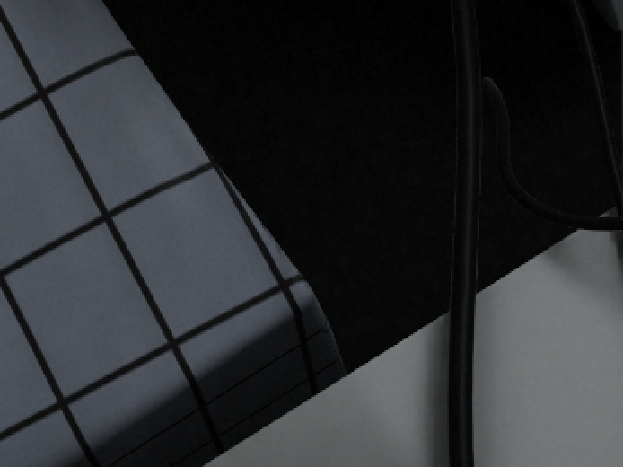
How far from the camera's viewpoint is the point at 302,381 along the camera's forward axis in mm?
891

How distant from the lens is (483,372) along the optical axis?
695mm

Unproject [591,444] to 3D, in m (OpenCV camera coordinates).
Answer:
(0.074, 0.056, 0.687)

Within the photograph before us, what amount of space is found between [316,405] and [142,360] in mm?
125

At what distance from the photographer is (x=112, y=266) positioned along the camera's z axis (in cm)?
81.9

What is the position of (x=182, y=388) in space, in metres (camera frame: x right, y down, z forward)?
(-0.041, 0.049, 0.811)

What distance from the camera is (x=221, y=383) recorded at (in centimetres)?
83.1

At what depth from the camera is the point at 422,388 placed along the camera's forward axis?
696mm

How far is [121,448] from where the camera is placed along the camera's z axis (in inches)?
32.56

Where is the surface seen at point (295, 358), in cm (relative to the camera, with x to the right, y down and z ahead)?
(-0.5, 4.1, 85.8)

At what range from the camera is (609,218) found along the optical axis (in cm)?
68.5

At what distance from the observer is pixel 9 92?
0.838m

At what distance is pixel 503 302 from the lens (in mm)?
699
